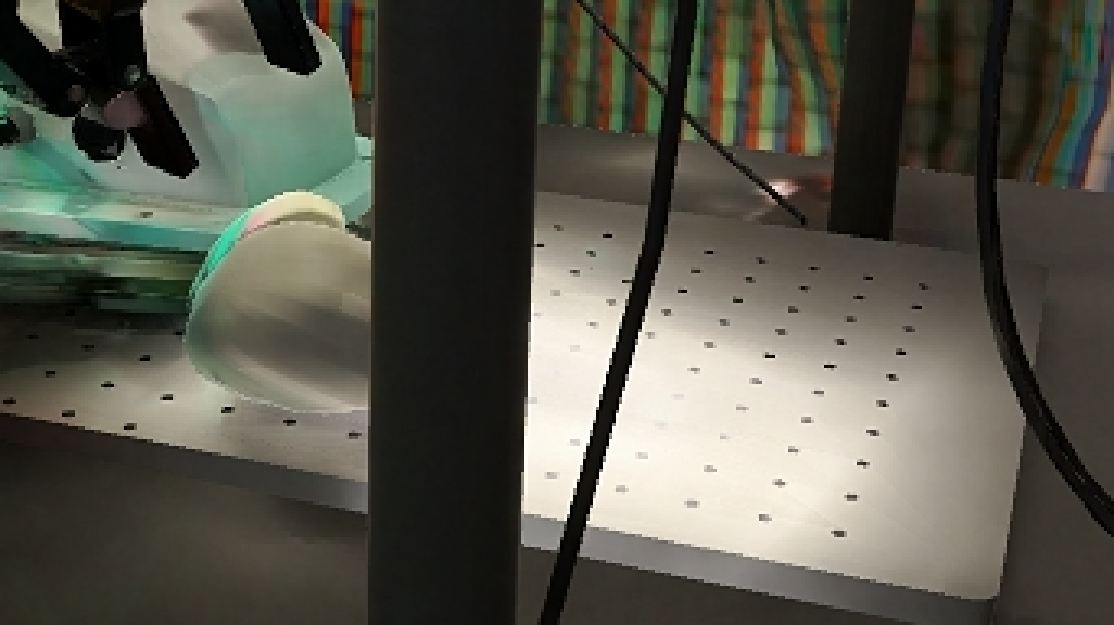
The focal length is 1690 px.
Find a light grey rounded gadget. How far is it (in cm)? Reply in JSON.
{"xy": [281, 258], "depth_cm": 56.3}
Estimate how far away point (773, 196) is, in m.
0.885
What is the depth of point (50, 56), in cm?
47.4
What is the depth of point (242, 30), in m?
0.711
